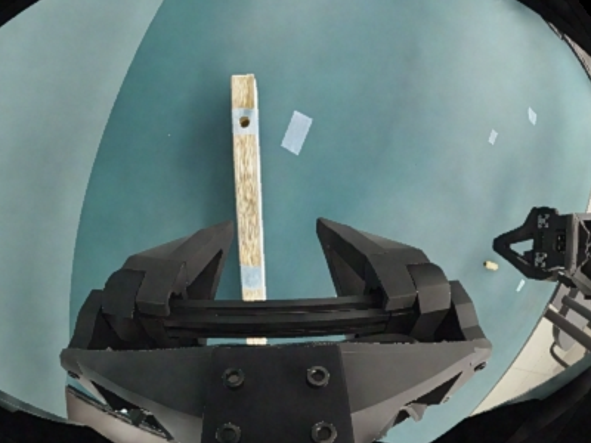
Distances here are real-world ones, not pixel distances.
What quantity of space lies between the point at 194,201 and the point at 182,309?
161mm

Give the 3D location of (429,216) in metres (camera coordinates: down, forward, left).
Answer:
(-0.007, 0.257, -0.139)

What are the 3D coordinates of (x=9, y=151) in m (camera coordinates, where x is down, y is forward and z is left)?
(-0.055, 0.107, 0.198)

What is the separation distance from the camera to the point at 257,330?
0.086 m

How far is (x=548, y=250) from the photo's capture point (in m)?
0.141

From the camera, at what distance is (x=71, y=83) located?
14.1 centimetres

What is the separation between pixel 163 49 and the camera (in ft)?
0.644

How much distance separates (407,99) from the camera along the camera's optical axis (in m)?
0.230

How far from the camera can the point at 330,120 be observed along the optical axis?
228 millimetres

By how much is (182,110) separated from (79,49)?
11.0 centimetres

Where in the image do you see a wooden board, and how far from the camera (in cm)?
(247, 138), 17.4 cm

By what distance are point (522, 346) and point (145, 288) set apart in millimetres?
572

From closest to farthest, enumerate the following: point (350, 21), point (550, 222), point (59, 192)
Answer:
point (550, 222) → point (59, 192) → point (350, 21)

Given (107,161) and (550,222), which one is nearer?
(550,222)

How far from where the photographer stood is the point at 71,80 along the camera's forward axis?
14.0cm

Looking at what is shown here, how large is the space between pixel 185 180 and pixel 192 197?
16 mm

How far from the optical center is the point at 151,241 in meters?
0.233

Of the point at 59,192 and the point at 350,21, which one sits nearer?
the point at 59,192
